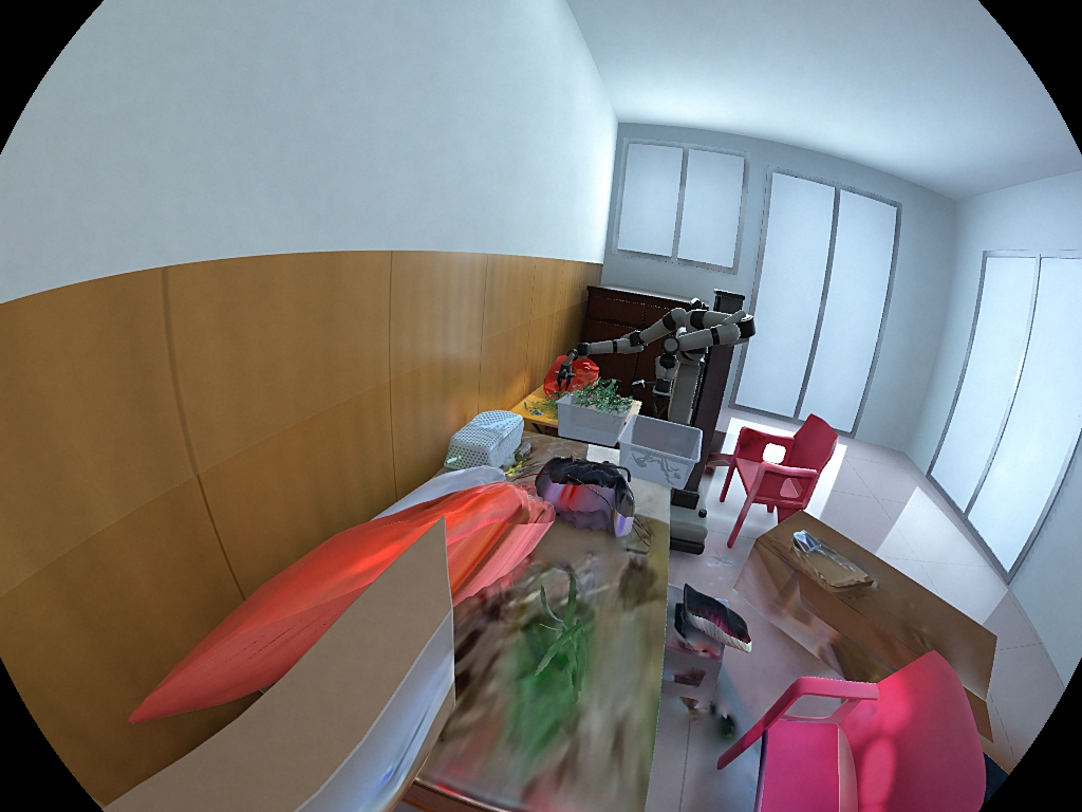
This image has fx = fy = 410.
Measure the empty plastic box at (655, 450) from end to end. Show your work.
True size: about 29.0 cm
Endpoints: (617, 441), (699, 461)
Apparent size = sqrt((699 - 617)^2 + (461 - 441)^2) = 84 px
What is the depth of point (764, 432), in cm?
208.2
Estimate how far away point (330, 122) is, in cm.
61.8
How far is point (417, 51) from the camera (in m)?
0.757
